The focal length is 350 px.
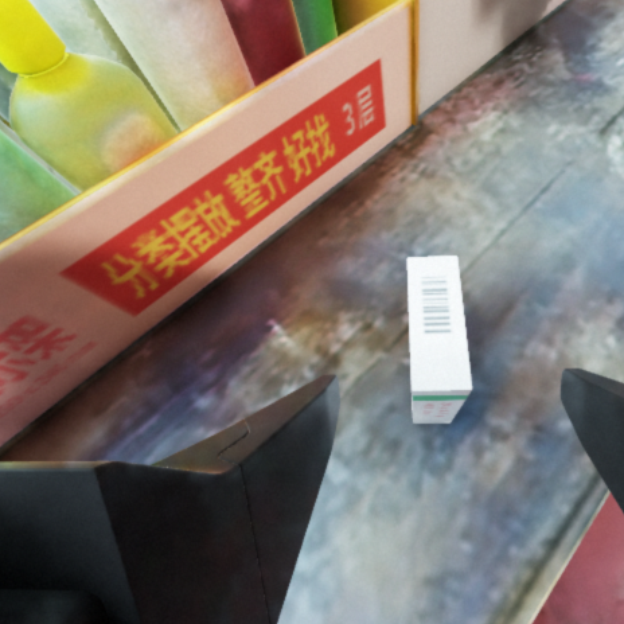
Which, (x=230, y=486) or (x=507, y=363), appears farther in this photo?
(x=507, y=363)

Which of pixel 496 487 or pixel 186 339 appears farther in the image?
pixel 186 339

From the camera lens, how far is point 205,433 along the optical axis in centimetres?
21.1

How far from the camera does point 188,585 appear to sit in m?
0.051

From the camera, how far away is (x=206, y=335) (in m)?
0.238

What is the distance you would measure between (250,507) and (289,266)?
19.1cm

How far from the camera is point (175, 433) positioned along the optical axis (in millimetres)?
216

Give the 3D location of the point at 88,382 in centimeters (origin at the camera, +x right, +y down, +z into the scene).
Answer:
(-12.3, 4.1, 24.7)

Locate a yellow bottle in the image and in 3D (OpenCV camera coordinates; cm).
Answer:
(93, 101), at (-8.3, -8.7, 16.4)

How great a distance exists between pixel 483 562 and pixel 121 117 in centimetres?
25.1

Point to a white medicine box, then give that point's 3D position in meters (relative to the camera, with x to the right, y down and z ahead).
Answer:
(439, 332), at (0.047, 0.007, 0.115)

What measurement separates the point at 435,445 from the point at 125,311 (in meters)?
0.187

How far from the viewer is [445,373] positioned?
10.9cm

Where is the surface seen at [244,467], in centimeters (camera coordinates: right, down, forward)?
(-0.9, 2.5, 6.1)

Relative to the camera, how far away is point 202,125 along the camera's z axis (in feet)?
0.592

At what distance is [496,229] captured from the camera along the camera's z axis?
0.688ft

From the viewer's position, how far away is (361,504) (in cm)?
17.1

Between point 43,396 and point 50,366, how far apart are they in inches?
0.88

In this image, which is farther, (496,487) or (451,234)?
(451,234)
